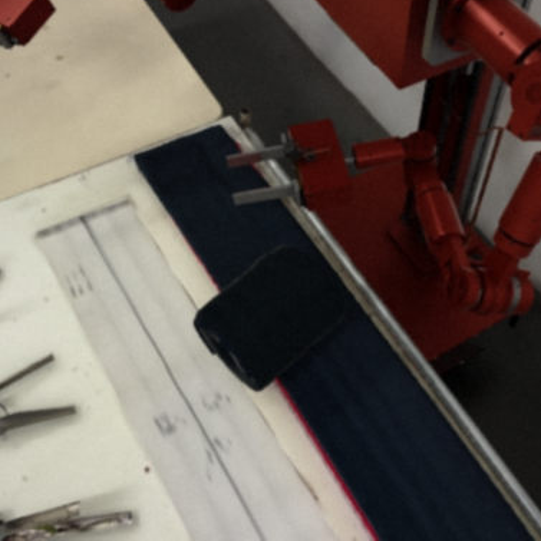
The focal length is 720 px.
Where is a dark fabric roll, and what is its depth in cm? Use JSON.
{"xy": [251, 312], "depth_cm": 91.8}
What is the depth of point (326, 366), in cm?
102.1
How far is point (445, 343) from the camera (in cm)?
169.0
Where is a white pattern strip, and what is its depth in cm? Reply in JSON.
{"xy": [112, 303], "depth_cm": 108.0}
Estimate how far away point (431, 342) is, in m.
1.69
